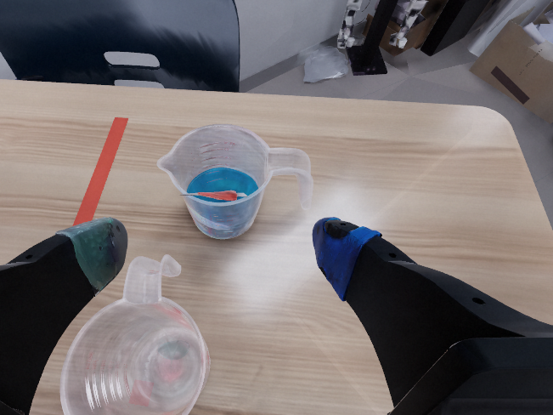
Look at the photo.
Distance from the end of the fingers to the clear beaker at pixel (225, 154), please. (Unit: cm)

18.0 cm.

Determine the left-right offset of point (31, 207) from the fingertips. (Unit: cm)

Left 24.6 cm.

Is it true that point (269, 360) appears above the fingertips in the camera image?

No.

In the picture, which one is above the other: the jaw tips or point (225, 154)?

Point (225, 154).

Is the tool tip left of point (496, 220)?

Yes.

